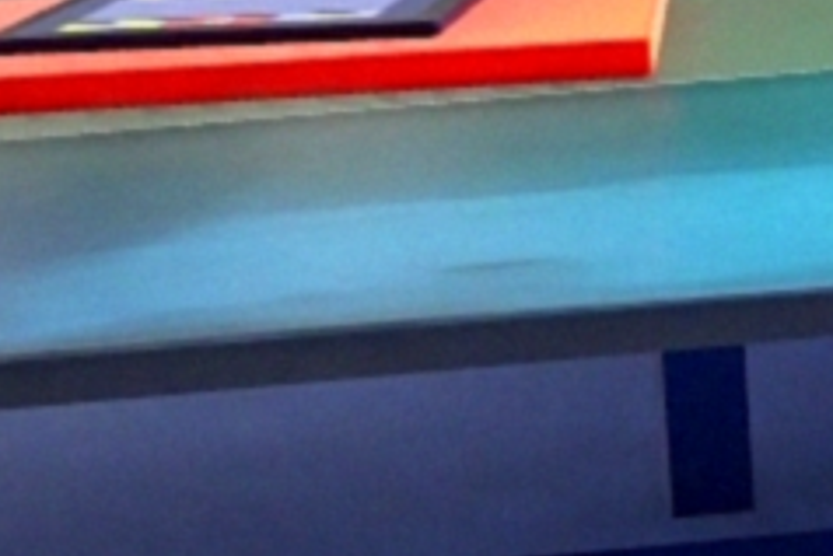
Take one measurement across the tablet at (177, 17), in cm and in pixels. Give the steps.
Real span ≈ 25.3 cm
Endpoints: (7, 26), (475, 4)
Span in the image = √((475 − 7)² + (26 − 4)²) = 469 px
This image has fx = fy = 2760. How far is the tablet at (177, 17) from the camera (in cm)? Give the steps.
Depth = focal length × real span ÷ span in the image = 2760 × 25.3 ÷ 469 = 148.9 cm
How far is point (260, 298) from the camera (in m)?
0.97
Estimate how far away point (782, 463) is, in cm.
279.3
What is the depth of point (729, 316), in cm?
97.1
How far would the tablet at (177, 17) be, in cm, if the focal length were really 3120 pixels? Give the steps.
Depth = focal length × real span ÷ span in the image = 3120 × 25.3 ÷ 469 = 168.3 cm
